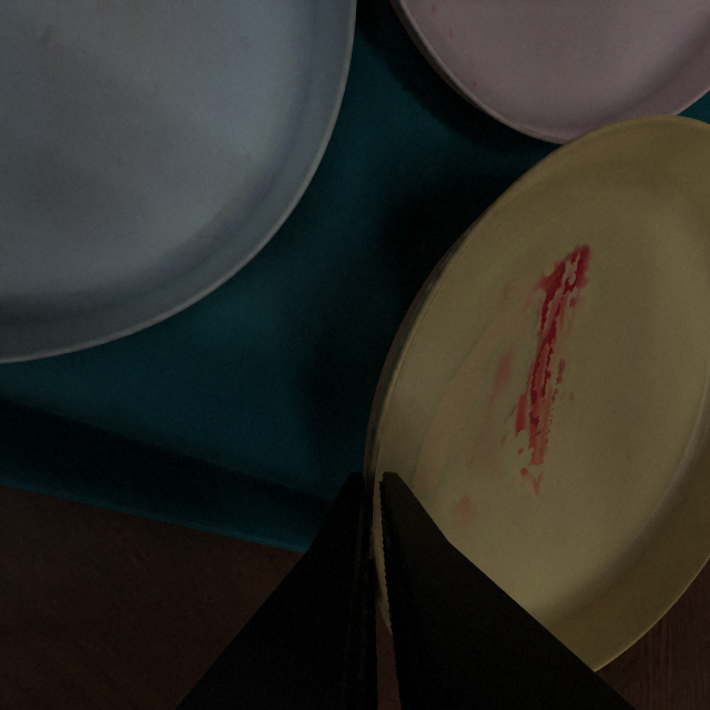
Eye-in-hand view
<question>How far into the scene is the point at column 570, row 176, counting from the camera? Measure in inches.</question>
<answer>about 4.1 in</answer>
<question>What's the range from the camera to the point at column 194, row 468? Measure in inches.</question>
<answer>about 5.1 in</answer>
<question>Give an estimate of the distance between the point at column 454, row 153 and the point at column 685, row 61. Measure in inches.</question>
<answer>about 4.1 in</answer>
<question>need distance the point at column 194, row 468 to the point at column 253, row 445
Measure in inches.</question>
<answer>about 0.9 in</answer>
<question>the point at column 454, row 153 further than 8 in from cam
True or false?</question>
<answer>false</answer>
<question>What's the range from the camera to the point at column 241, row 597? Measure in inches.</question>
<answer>about 6.2 in</answer>
